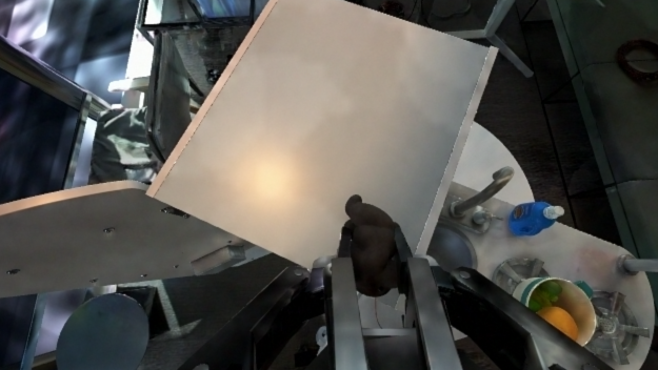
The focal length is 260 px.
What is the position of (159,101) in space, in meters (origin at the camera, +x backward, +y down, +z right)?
(-1.021, -0.307, -0.618)

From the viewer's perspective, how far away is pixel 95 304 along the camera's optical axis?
142.7 centimetres

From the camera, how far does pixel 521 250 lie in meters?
0.548

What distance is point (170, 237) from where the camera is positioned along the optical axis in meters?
0.386

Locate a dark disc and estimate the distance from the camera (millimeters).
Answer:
(110, 346), 1362 millimeters

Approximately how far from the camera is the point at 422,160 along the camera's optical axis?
238 millimetres

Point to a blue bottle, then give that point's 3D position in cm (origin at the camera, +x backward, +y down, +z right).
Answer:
(519, 223), at (-52.0, 8.2, 41.1)

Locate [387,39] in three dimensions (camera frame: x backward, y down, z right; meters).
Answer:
(-0.279, -0.156, 0.065)

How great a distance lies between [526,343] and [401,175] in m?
0.166

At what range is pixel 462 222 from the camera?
0.563 m

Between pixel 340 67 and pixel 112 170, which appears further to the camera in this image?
pixel 112 170

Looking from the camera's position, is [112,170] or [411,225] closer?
[411,225]

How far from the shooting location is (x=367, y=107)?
25.8cm

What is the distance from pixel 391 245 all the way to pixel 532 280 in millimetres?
527

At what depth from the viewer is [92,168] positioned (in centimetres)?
157.8

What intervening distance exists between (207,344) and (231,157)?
19.4 centimetres

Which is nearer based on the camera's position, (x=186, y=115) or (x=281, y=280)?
(x=281, y=280)

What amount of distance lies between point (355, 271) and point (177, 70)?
136.0 cm

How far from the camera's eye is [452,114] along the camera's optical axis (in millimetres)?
248
